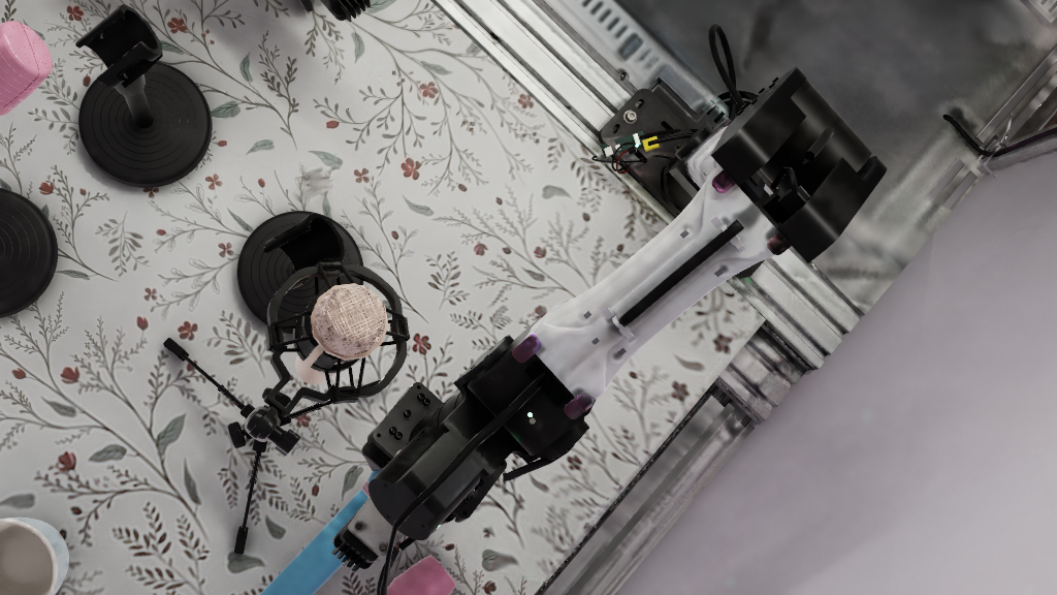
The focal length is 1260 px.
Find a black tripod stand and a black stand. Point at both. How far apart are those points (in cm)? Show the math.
Black tripod stand: at (271, 419), depth ≈ 81.6 cm
Black stand: at (135, 116), depth ≈ 106.5 cm
Gap in the image plane ≈ 28.6 cm
Depth gap = 106.5 − 81.6 = 24.9 cm
Distance = √(gap in the image plane² + depth gap²) = √(28.6² + 24.9²) = 37.9 cm
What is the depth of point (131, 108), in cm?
104.4
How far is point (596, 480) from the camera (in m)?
1.17
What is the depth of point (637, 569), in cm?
120.1
